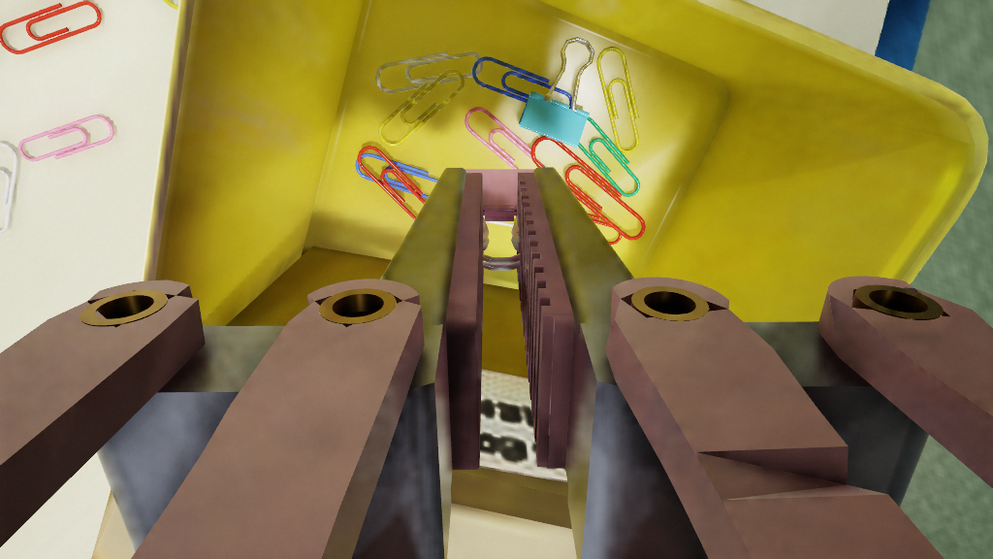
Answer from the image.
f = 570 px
Am I, at my fingertips, closer than 5 centimetres to the teal binder clip seen at 560,121? no
Which gripper-frame move puts the fingers right at the yellow paper clip seen at 632,94? right: 4.3 centimetres, up: 1.3 centimetres, forward: 8.4 centimetres
Distance and direction, both horizontal and vertical, from the gripper's aim to the white paper clip seen at 418,80? left: 2.4 centimetres, up: 1.7 centimetres
gripper has to go right for the red paper clip seen at 583,200? yes
Forward gap along the gripper's pointing direction between gripper tips and the white paper clip seen at 418,80? 8.4 centimetres
